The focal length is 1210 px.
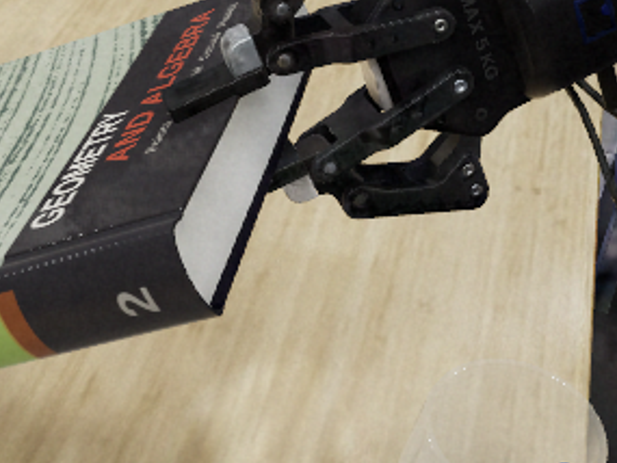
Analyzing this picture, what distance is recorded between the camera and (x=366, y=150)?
0.45 meters

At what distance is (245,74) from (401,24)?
5.8cm

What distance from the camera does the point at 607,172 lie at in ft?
1.82

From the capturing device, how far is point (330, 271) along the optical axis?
0.76m

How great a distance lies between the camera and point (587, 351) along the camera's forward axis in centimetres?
73.4

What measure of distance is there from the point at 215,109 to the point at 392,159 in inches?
17.31

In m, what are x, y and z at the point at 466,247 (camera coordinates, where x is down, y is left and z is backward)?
(0.011, -0.105, -0.793)

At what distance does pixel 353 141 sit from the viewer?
0.45 metres

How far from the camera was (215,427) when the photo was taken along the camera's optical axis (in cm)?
65.8

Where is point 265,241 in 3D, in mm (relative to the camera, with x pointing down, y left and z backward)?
(6, 27, -773)

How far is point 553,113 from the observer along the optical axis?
36.42 inches

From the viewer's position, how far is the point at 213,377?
68.3cm

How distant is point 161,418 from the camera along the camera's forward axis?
658 millimetres

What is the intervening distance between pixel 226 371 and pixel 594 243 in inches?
11.02

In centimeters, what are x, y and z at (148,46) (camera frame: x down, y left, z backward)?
(-7.8, 6.7, -51.0)
